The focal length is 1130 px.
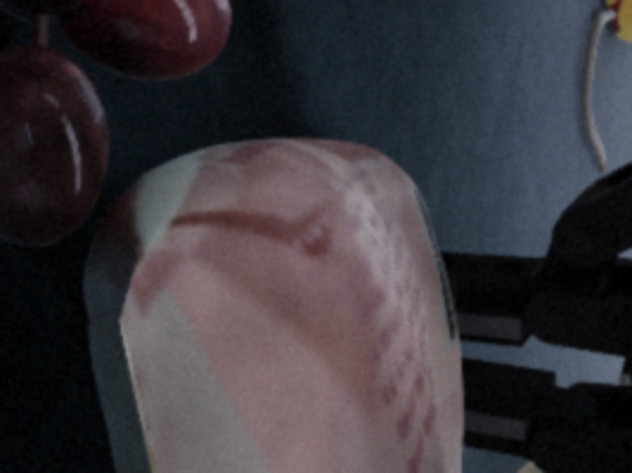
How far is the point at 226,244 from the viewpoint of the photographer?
0.390 feet

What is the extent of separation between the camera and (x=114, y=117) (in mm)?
188

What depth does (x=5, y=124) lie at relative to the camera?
13.1cm

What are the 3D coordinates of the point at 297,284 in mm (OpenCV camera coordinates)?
(-2, 5, 125)

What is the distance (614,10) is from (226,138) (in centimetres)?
33.9

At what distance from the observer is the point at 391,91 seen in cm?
29.2

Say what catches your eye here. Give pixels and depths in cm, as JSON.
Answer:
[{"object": "pale pink snack bag", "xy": [294, 351], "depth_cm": 12.0}]

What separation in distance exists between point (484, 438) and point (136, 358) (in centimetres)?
17.1

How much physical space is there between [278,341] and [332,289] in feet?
0.044

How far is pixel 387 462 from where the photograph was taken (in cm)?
12.9

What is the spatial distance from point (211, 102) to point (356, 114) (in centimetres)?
6.6

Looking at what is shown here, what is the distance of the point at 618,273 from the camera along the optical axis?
0.790 ft

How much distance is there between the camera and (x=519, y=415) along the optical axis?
0.799 ft

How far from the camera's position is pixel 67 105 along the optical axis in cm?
13.3

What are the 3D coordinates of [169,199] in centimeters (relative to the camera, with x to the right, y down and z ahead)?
(-1.5, -0.4, 12.2)

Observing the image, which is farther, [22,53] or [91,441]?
[91,441]
